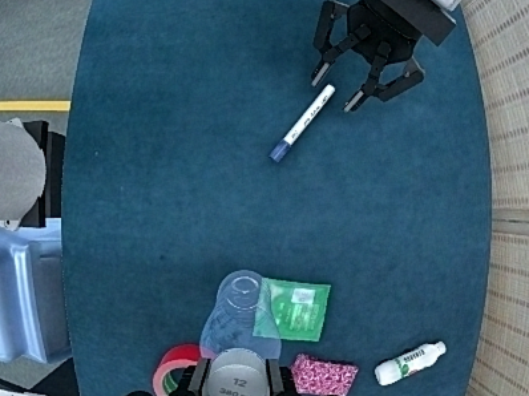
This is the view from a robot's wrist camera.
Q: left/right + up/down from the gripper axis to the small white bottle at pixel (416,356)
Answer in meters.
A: right: 0.258, down: 0.144
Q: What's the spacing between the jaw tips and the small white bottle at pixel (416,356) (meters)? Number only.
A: 0.373
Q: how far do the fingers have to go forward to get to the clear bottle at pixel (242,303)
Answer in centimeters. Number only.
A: 5.6
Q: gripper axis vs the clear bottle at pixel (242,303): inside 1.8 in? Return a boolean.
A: True
